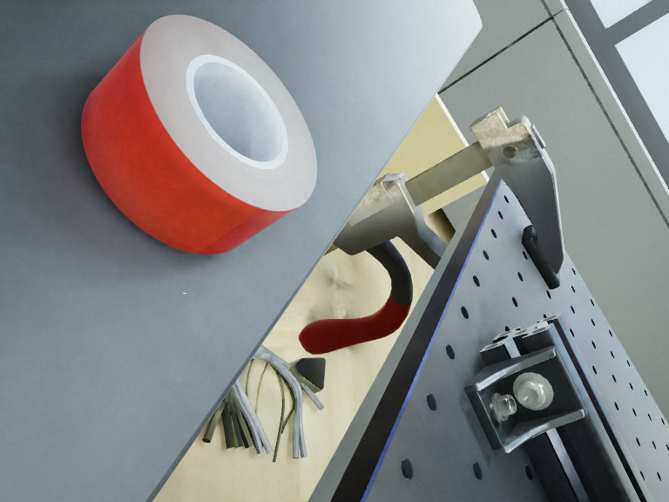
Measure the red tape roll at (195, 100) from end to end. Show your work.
Physical size ≈ 4.6 cm
Edges: (118, 61), (276, 220)
Apparent size = √((276 − 118)² + (220 − 61)²) = 224 px
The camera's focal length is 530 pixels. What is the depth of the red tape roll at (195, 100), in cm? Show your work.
Depth = focal length × physical size / apparent size = 530 × 4.6 / 224 = 10.9 cm
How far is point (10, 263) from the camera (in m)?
0.095
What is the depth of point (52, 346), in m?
0.094
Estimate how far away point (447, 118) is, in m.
1.399
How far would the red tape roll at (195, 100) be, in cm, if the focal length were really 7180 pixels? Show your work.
Depth = focal length × physical size / apparent size = 7180 × 4.6 / 224 = 147.4 cm
